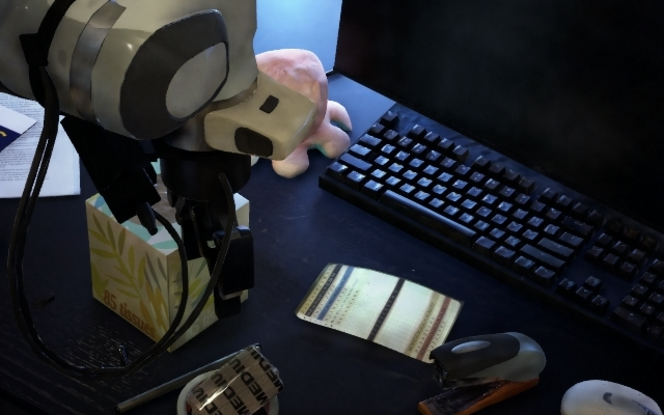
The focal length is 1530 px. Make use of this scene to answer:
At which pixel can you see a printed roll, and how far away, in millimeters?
[254, 388], 1378 millimeters

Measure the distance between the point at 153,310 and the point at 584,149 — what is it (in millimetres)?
460

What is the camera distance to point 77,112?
43.16 inches

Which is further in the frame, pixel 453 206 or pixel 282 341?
pixel 453 206

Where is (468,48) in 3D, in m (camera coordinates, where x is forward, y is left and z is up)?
(1.569, -0.140, 0.164)

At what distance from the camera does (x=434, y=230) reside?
5.295 ft

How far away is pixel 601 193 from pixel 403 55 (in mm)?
259

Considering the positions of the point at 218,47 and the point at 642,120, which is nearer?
the point at 218,47

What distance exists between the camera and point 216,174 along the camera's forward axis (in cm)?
121.2

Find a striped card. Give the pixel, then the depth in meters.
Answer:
(403,321), 1.529 meters

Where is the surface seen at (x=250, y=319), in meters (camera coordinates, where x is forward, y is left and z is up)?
(1.528, 0.082, -0.112)

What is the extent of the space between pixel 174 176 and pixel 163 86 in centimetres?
17.3

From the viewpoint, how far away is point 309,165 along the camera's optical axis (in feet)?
5.65

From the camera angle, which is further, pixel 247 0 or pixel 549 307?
pixel 549 307

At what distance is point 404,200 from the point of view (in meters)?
1.63

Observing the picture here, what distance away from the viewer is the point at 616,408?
1416mm

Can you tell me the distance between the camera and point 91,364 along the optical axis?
1469 mm

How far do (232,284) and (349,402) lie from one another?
10.24 inches

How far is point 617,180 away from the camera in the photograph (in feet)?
5.02
